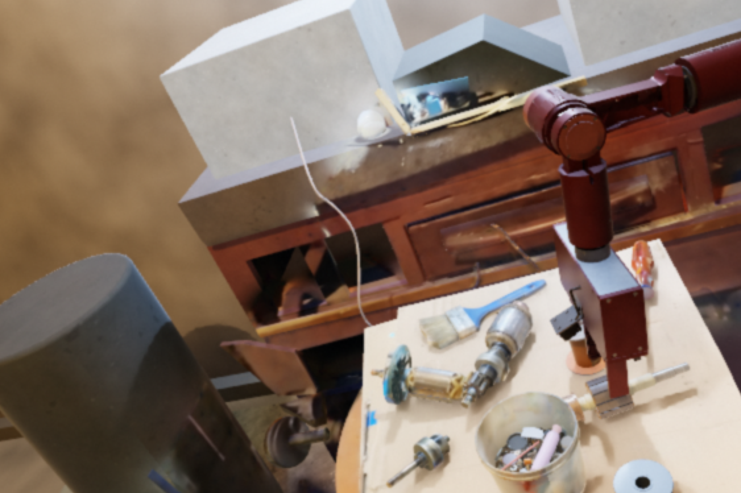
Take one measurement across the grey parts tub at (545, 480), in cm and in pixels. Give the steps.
True size ≈ 11.2 cm
Edges: (474, 444), (580, 444)
Apparent size = 580 − 474 = 106 px
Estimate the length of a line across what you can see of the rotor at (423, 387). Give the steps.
True size ≈ 10.2 cm
Edges: (385, 367), (452, 402)
Apparent size = √((452 − 385)² + (402 − 367)²) = 76 px
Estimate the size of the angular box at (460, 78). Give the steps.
True size ≈ 31.4 cm
Edges: (389, 112), (545, 39)
Apparent size = √((545 − 389)² + (112 − 39)²) = 172 px
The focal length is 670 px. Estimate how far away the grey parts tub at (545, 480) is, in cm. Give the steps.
Depth = focal length × true size / apparent size = 670 × 11.2 / 106 = 70.8 cm
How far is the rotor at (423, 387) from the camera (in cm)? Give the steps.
Depth = focal length × true size / apparent size = 670 × 10.2 / 76 = 89.9 cm
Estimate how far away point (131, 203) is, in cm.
195.7
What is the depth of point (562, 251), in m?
0.76
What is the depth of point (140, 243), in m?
2.03
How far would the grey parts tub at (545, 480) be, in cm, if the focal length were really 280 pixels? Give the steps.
Depth = focal length × true size / apparent size = 280 × 11.2 / 106 = 29.6 cm
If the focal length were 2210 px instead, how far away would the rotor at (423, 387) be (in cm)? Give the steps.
Depth = focal length × true size / apparent size = 2210 × 10.2 / 76 = 296.6 cm
